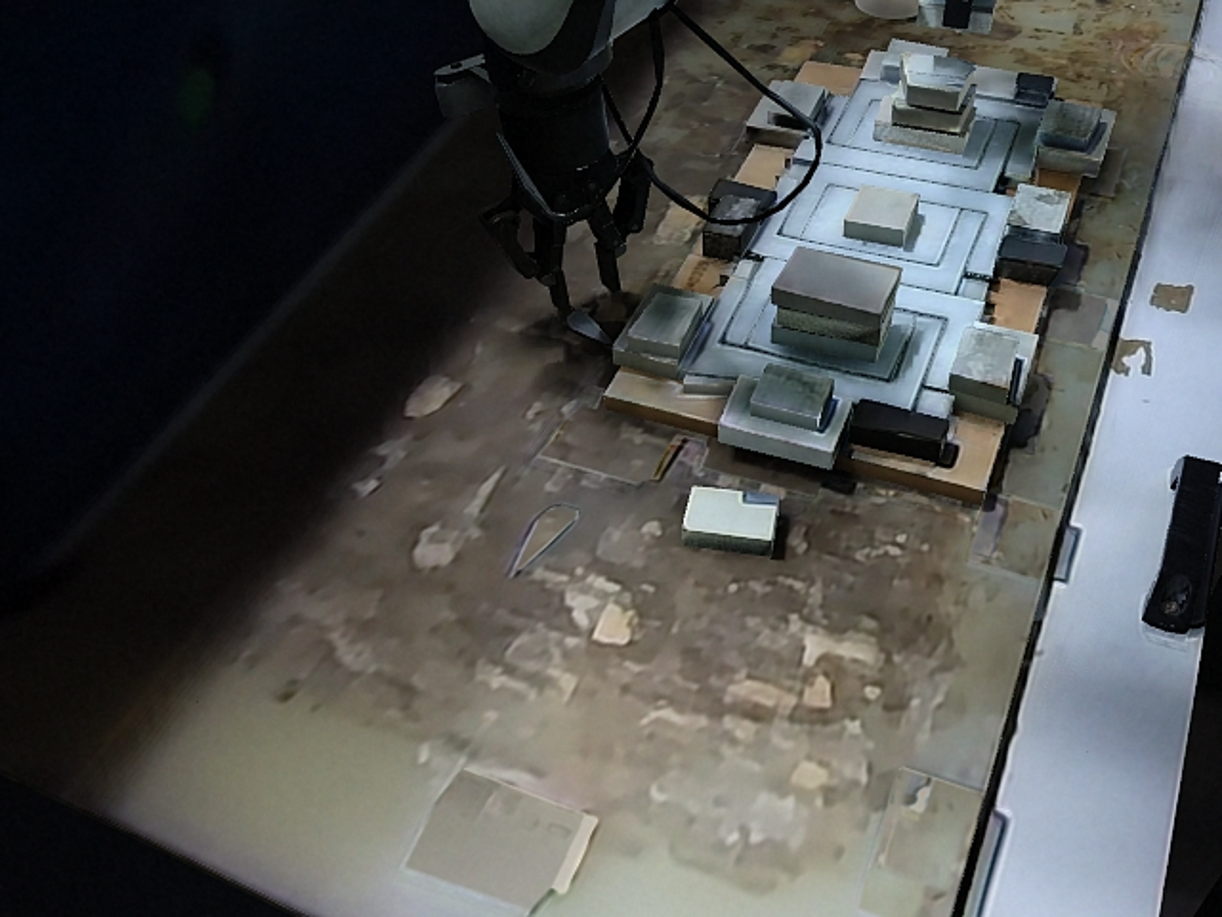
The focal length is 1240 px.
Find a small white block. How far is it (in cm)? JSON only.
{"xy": [718, 518], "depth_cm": 84.4}
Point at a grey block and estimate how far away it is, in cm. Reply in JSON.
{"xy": [837, 327], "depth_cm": 90.7}
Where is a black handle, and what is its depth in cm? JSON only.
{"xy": [1165, 604], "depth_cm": 79.3}
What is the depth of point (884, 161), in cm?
109.2
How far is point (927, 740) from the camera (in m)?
0.740
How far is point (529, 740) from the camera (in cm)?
76.0
